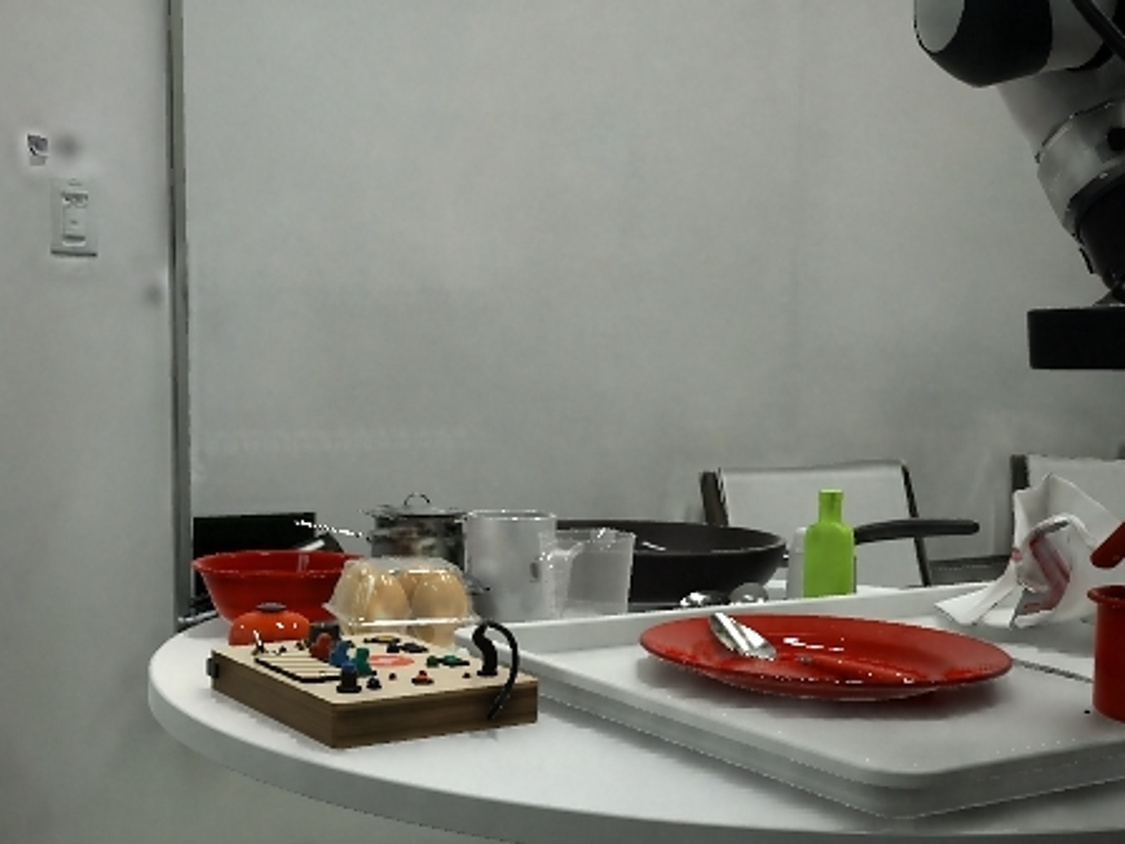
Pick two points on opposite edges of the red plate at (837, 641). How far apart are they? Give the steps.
Actual size ≈ 24.6 cm
Edge pixels: (640, 645), (1011, 668)
Apparent size = √((1011 - 640)² + (668 - 645)²) = 372 px
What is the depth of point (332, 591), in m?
1.229
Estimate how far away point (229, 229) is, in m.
2.177
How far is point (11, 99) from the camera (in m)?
2.023
